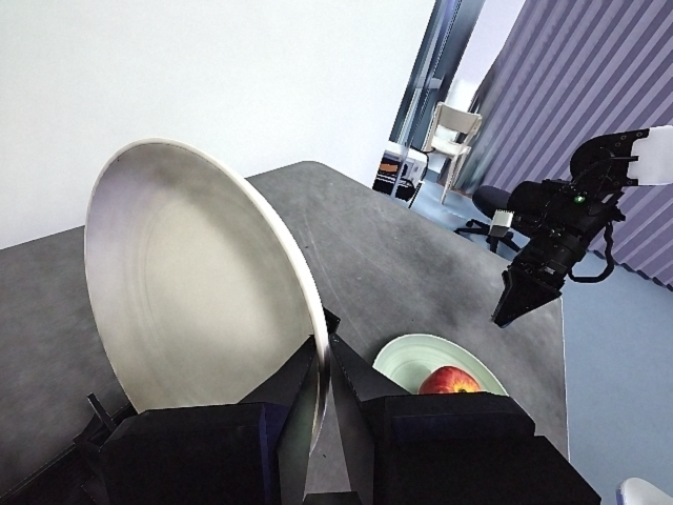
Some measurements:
[request] From where the camera stands, is the spot at pixel <131, 284> or the spot at pixel <365, 351> closer?
[reply] spot at pixel <131, 284>
[request] Any idea how far the spot at pixel <365, 351> is from the spot at pixel <364, 288>? Report lengths in mm. Just the number.
[reply] 126
[request] Now determine: the spot at pixel <305, 100> or the spot at pixel <364, 288>, which is farther from the camera?
[reply] spot at pixel <305, 100>
[request] Check whether the distance from the camera to the spot at pixel <86, 440> exceeds 500 mm. Answer yes or no.
[reply] No.
[request] What is the distance between the camera and the spot at pixel <324, 345>? Report lengths in mm. Just the number.
[reply] 108
[request] At what distance from the camera does the spot at pixel <294, 382> appear? Report lengths in mm. Just the number.
[reply] 83
